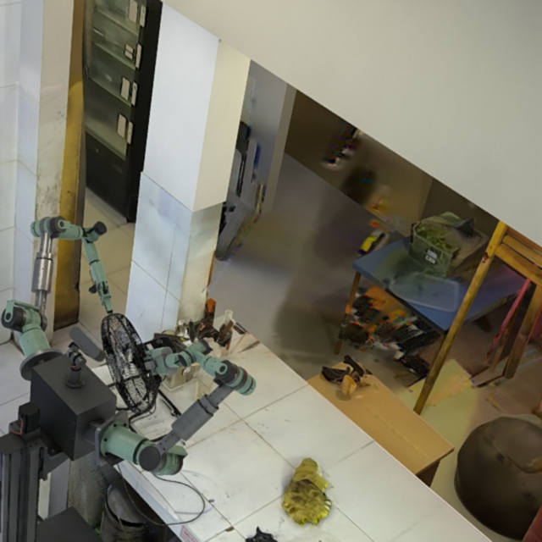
What is the true 3D distance from the yellow green rag near column 301, row 494 to point column 356, row 477? Tell me briefly.
=> Just about 0.28 meters.
what is distance between point column 395, row 0 and point column 402, row 44
Tell me briefly.
=> Just about 0.13 meters.
camera to the yellow green rag near column 301, row 494 longer than camera to point column 21, row 137? (yes/no)
=> No.
How much more depth does the black fan near column 154, row 345 have than point column 89, row 428? Tell me briefly.
=> Depth difference is 0.59 meters.
what is distance of point column 25, row 98 to the camera
Tell me briefly.
=> 4.80 meters, roughly.
What's the depth to point column 168, row 496? Tell me briefly.
=> Looks like 3.90 meters.
How far apart, point to point, are point column 168, row 496 and the black fan near column 154, row 345? Tell me briefly.
=> Approximately 0.59 meters.
